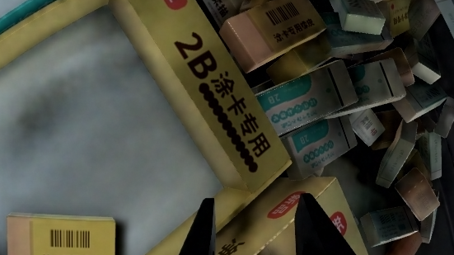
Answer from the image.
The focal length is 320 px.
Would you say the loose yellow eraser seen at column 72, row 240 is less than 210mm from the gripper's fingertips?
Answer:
yes
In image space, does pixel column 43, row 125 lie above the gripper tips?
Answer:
yes
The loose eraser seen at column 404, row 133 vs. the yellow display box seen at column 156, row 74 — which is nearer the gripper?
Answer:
the yellow display box
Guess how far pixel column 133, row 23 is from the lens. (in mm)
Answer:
137mm
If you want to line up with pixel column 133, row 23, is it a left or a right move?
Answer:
left
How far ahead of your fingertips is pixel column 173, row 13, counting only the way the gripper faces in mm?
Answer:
80mm
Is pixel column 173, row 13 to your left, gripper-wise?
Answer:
yes
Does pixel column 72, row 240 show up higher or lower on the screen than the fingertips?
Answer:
lower
